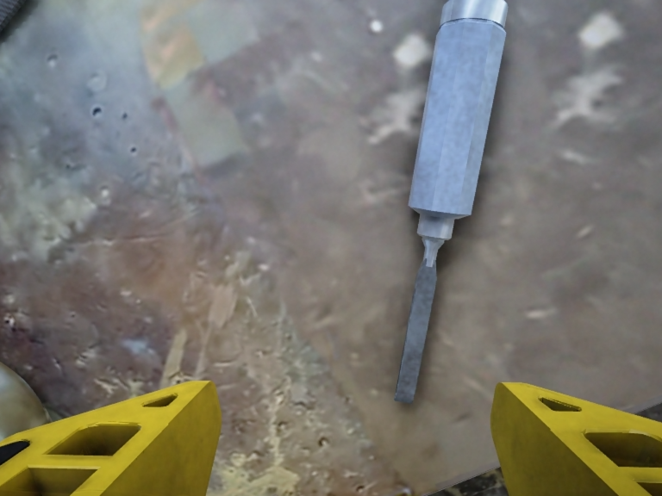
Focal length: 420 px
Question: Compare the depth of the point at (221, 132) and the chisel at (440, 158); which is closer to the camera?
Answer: The chisel at (440, 158) is closer.

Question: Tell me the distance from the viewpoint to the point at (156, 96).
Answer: Close to 227mm.

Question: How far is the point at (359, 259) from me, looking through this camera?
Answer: It's 234mm away.

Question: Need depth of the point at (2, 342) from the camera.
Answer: Depth: 258mm.

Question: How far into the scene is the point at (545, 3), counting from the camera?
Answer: Its depth is about 207mm.

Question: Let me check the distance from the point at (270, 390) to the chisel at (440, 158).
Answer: 165mm

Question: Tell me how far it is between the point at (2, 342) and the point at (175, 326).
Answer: Roughly 118mm in a straight line.

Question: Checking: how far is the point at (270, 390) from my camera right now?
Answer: 251mm or so.

